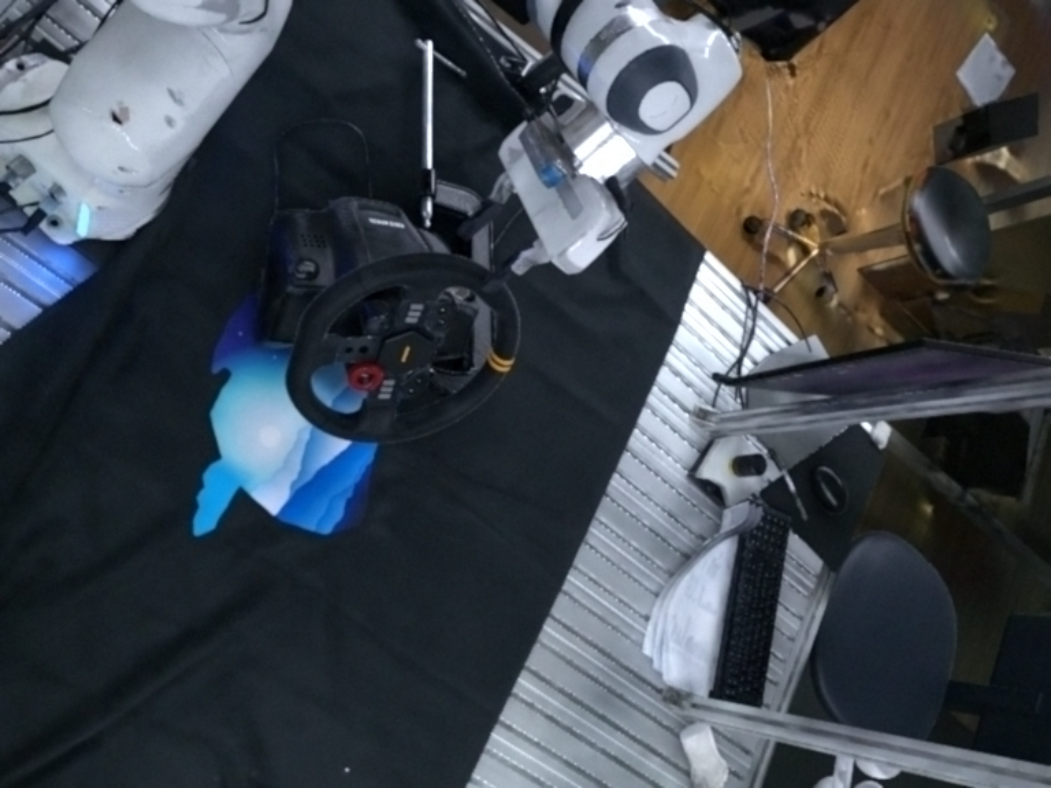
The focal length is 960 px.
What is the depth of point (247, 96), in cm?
120.4
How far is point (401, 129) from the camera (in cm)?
131.3
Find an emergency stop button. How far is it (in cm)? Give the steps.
Location: (723, 465)
Edge pixels: (704, 448), (752, 492)
Apparent size = √((752 − 704)² + (492 − 448)²) = 65 px
Physical size ≈ 10.6 cm
Distance from the camera = focal length × physical size / apparent size = 960 × 10.6 / 65 = 156.6 cm
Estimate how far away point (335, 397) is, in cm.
121.8
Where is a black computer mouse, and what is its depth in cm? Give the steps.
Location: (831, 491)
Edge pixels: (816, 462), (841, 512)
Apparent size = √((841 − 816)² + (512 − 462)²) = 56 px
Physical size ≈ 9.8 cm
Distance from the camera = focal length × physical size / apparent size = 960 × 9.8 / 56 = 168.0 cm
